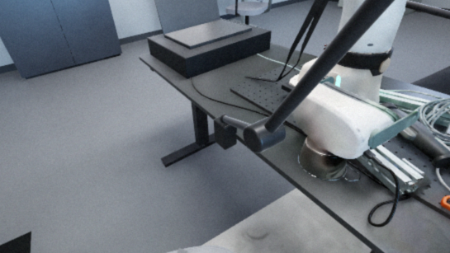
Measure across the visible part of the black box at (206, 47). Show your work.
True size ≈ 51.2 cm
Opposite edges: (159, 60), (271, 31)
Size in the image = √((271 − 159)² + (60 − 31)²) = 116 px
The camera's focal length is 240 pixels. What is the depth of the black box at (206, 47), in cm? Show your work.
Depth = focal length × true size / size in the image = 240 × 51.2 / 116 = 105.9 cm
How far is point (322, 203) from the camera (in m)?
0.447
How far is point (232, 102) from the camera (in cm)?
76.4
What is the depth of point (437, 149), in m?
0.471
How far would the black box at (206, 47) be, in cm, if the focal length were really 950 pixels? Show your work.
Depth = focal length × true size / size in the image = 950 × 51.2 / 116 = 419.3 cm
